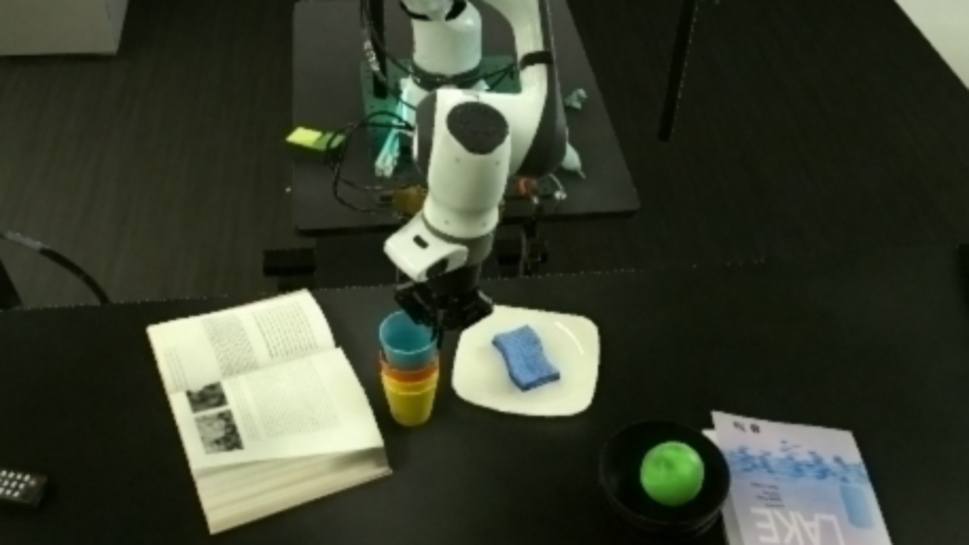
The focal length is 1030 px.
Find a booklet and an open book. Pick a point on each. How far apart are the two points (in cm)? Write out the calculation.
Booklet: pixel (785, 505), depth ≈ 135.1 cm
Open book: pixel (238, 416), depth ≈ 135.3 cm
Gap in the image plane ≈ 72.6 cm
Depth gap = 135.3 - 135.1 = 0.2 cm
Total distance = sqrt(gap in the image plane^2 + depth gap^2) = sqrt(72.6^2 + 0.2^2) = 72.6 cm
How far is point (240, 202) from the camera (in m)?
2.92
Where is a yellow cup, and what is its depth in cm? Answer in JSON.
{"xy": [401, 403], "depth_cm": 140.7}
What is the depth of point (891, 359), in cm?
160.0
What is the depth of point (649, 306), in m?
1.65
